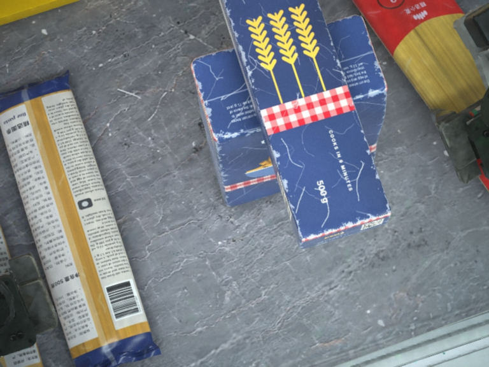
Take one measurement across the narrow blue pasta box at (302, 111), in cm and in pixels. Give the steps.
Real size: about 7.0 cm
Opposite edges: (259, 126), (351, 96)
Apparent size = sqrt((351 - 259)^2 + (126 - 96)^2) = 97 px
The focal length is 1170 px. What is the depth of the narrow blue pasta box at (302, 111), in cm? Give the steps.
Distance from the camera = focal length * real size / apparent size = 1170 * 7.0 / 97 = 84.4 cm
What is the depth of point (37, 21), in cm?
113.1
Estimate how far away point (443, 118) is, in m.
0.992
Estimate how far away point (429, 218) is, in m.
1.065
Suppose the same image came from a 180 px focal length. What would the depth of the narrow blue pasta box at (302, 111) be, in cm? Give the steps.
Distance from the camera = focal length * real size / apparent size = 180 * 7.0 / 97 = 13.0 cm
